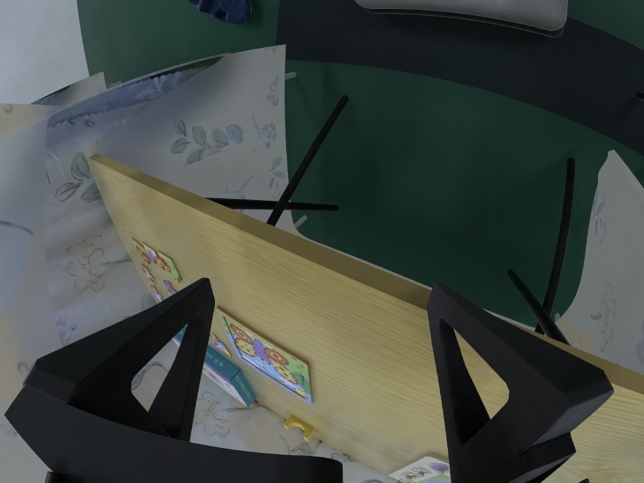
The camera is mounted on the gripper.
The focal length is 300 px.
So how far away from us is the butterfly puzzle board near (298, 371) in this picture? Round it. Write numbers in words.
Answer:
fourteen inches
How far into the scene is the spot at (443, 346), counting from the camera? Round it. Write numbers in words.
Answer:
four inches
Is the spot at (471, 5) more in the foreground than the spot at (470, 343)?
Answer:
no
